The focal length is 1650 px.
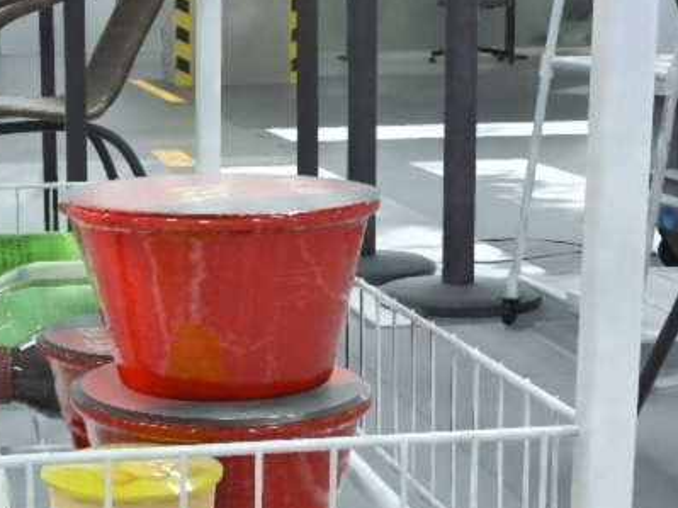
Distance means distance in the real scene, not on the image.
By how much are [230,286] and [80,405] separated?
83 mm

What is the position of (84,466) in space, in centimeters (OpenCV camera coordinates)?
(-8.9, 7.5, 57.6)

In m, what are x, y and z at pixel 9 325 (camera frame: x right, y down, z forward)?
(-0.183, 0.040, 0.910)

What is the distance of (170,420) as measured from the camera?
60.6cm

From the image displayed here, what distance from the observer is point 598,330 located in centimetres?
51.9

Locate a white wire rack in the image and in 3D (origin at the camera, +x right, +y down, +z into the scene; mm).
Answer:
(619, 211), at (85, -13, 513)

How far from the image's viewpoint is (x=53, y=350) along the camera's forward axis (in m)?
0.764

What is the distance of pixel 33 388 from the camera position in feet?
2.814

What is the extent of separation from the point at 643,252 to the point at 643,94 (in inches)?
1.91

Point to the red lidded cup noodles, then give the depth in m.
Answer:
(206, 310), 0.606 m

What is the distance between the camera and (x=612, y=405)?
1.716 ft

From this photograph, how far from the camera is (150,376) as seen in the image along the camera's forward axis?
62.5 centimetres

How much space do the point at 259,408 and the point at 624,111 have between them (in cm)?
19.2

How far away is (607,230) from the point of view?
51.3cm

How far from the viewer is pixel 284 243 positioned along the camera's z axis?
1.978 ft

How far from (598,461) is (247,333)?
148 mm
